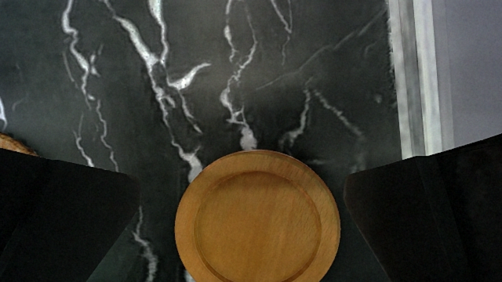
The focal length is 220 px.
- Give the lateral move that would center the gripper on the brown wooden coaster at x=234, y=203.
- left 0.2 inches
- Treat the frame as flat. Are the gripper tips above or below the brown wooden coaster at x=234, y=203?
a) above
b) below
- a
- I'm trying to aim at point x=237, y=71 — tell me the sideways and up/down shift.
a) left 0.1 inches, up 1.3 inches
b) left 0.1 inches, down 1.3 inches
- a
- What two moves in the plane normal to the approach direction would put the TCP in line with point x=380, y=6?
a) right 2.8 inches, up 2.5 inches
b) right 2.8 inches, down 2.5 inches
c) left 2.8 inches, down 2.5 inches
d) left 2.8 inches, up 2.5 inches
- a
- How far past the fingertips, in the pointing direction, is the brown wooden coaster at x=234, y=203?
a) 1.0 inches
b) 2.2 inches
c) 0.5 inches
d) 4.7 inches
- c
